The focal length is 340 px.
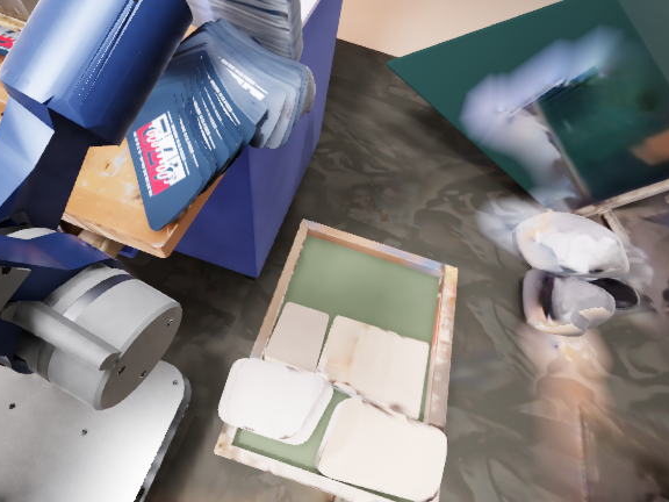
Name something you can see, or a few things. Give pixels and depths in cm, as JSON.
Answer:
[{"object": "blue-grey packaging card", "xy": [275, 142], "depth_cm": 49.3}, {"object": "beige foam block", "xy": [382, 375], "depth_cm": 65.5}]

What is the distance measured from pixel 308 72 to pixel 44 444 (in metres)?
0.940

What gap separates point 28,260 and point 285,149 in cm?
97.6

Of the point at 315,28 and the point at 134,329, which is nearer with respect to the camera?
the point at 134,329

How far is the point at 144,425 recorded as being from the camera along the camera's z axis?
774 mm

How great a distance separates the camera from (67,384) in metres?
0.151

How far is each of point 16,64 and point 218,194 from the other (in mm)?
767

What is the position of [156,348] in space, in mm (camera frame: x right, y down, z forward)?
(-100, 54, 187)

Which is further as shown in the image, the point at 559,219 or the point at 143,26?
the point at 559,219

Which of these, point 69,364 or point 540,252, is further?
point 540,252

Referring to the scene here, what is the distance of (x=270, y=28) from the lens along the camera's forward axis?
0.539 metres

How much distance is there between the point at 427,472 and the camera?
564 mm

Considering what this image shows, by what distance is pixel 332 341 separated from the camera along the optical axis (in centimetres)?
67.1

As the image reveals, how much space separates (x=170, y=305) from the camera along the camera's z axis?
17.7cm

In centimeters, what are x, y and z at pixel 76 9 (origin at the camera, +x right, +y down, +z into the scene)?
(-12.2, -11.3, 15.5)

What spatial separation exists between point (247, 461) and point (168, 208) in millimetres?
432

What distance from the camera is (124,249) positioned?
0.510m

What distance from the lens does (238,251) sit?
115.4 cm
